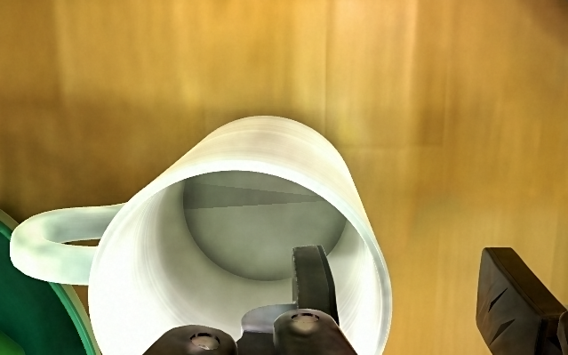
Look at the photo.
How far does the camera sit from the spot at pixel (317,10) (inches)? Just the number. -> 8.7
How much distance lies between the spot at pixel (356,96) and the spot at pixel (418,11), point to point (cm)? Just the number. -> 3.4
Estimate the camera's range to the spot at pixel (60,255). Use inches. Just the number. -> 6.7
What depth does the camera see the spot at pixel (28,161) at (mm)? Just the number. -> 241
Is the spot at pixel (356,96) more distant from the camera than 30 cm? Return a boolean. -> false
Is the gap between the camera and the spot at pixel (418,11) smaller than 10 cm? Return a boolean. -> false
